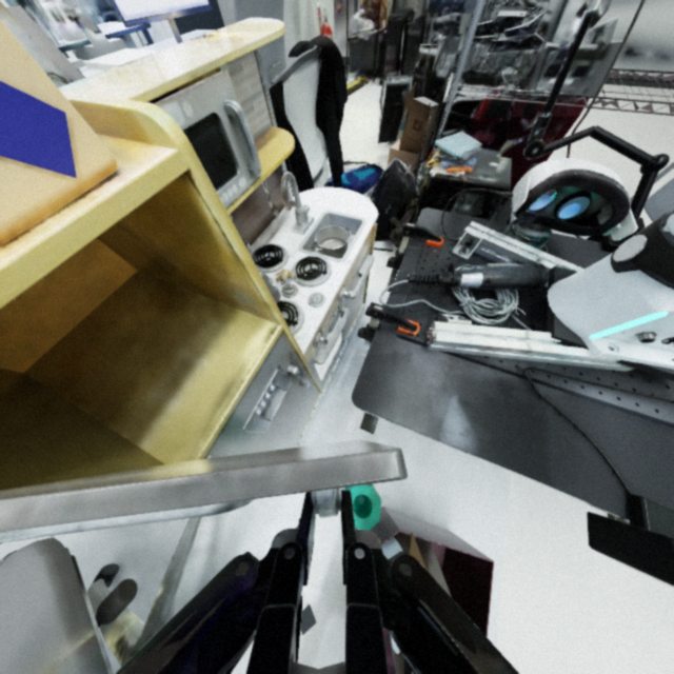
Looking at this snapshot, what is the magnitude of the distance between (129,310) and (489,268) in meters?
0.728

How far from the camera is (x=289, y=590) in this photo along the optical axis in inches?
3.01

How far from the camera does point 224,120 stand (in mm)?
375

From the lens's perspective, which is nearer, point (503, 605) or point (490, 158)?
point (503, 605)

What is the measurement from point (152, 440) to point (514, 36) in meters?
1.877

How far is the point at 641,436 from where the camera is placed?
31.3 centimetres

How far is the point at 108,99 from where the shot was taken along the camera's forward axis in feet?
0.467

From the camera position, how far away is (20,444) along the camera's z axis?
0.198m

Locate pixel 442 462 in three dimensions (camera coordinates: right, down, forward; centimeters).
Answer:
(47.5, 56.5, 89.9)

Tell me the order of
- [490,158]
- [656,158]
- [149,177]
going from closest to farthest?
[149,177] → [656,158] → [490,158]

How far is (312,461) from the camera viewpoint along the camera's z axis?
2.69 inches

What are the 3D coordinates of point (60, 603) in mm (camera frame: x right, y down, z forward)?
(-537, 518, 389)

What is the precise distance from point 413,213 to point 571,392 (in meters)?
1.292

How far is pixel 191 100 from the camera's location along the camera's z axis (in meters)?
0.320

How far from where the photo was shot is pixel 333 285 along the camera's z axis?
2.121ft

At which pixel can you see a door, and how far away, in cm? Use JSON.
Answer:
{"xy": [177, 494], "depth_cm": 6.6}

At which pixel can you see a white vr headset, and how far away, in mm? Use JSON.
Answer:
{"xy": [549, 201], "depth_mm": 420}

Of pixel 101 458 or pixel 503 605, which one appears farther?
pixel 503 605

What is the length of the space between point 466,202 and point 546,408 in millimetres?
1360
